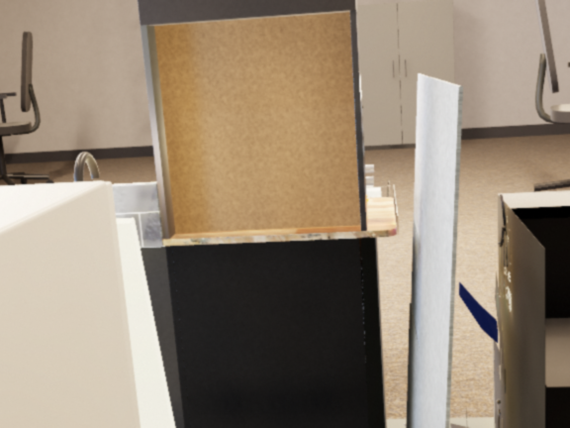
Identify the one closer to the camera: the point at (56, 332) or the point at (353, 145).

The point at (56, 332).

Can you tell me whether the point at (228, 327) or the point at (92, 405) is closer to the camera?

The point at (92, 405).

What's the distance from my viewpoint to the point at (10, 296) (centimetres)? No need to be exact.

44 cm.

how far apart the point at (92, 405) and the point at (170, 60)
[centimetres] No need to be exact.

79 cm.

